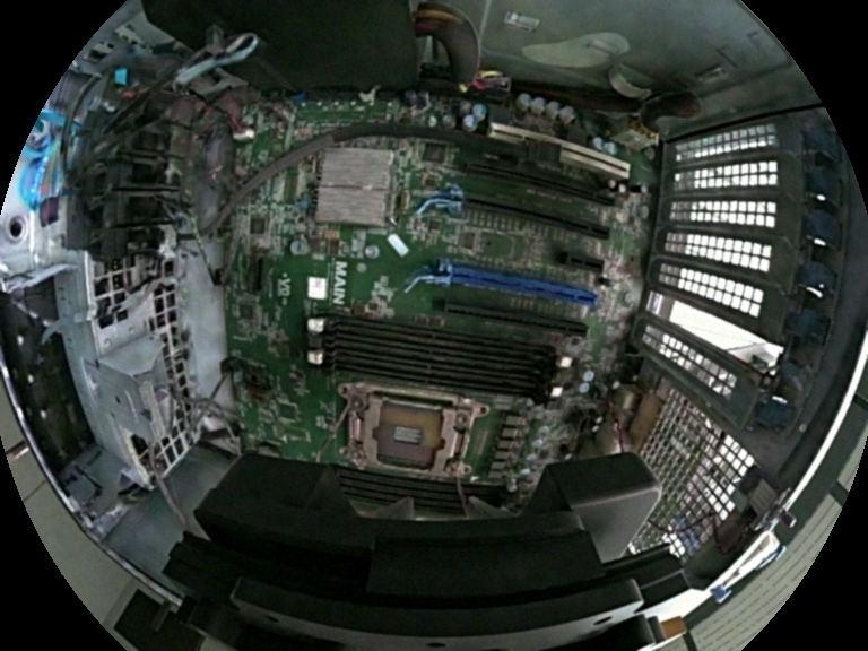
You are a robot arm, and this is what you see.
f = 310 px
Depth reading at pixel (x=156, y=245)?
13.0cm
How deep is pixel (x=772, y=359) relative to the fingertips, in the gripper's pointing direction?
6.4cm
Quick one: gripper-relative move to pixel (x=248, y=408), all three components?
15.3cm left, 0.2cm up, 7.0cm forward
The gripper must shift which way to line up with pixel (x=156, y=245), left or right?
left
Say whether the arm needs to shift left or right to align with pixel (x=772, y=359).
right
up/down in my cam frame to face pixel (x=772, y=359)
up
